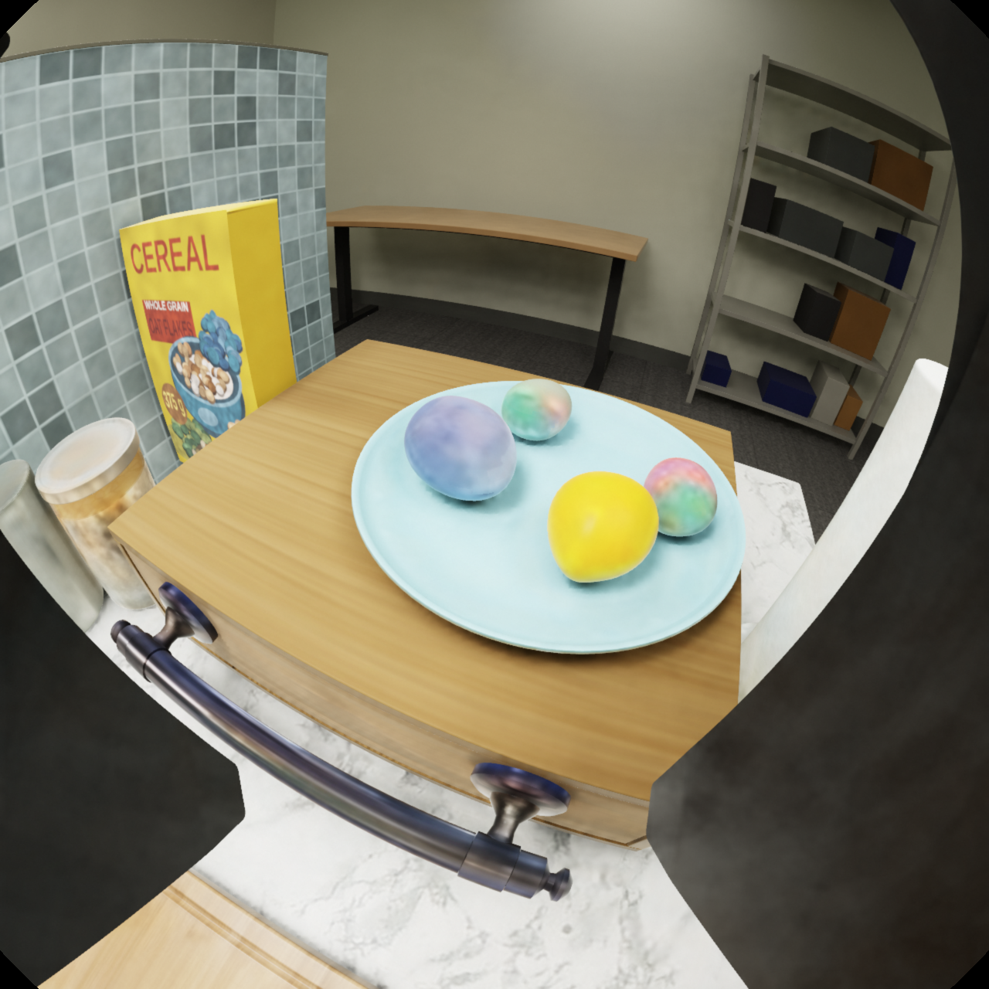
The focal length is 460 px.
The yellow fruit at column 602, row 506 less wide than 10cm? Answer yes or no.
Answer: Yes
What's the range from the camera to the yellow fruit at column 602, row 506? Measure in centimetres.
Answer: Around 21.5cm
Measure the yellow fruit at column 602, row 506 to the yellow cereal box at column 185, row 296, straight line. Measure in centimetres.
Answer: Around 38.6cm
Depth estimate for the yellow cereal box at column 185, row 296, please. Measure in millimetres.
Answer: Around 320mm
